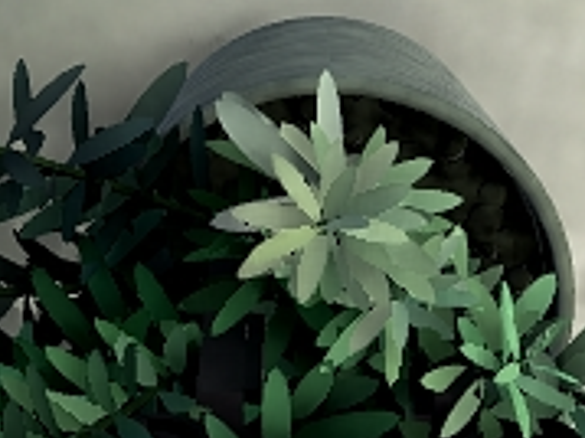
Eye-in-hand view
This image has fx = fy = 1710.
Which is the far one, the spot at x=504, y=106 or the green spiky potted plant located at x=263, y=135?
the spot at x=504, y=106
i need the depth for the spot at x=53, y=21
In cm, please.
28.4 centimeters
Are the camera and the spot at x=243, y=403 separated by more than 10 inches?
no
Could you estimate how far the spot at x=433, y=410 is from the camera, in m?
0.182 meters
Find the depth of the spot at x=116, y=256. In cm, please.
21.6 centimeters
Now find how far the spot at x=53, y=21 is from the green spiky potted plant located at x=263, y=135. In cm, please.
11.7 centimeters
